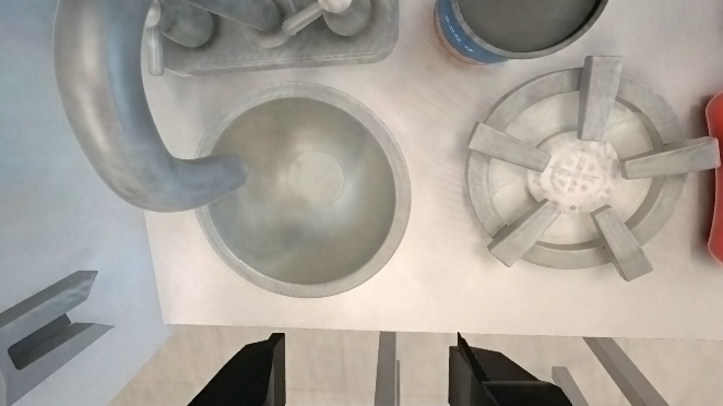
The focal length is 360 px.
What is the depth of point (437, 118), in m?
0.237
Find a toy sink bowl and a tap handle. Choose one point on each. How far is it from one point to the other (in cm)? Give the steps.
Toy sink bowl: at (335, 216), depth ≈ 31.4 cm
Tap handle: at (346, 8), depth ≈ 17.4 cm
Gap in the image plane ≈ 12.6 cm
Depth gap = 31.4 - 17.4 = 14.0 cm
Total distance = sqrt(gap in the image plane^2 + depth gap^2) = sqrt(12.6^2 + 14.0^2) = 18.8 cm
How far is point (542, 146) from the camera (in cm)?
22.3
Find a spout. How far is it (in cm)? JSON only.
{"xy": [106, 122], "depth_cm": 9.1}
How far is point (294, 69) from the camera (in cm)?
24.3
